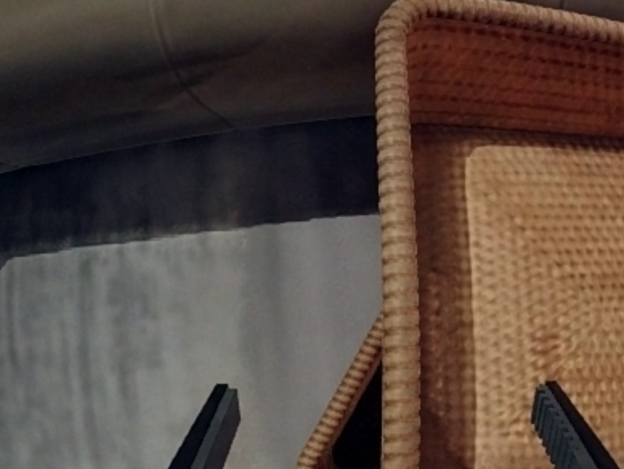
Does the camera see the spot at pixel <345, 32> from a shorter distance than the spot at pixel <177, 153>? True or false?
true

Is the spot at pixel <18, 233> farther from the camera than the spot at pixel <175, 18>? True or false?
true

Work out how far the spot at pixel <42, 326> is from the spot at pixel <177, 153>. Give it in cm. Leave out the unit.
22.3

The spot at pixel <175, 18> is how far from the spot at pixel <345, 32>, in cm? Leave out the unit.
9.6

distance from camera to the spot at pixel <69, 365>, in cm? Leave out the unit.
46.6

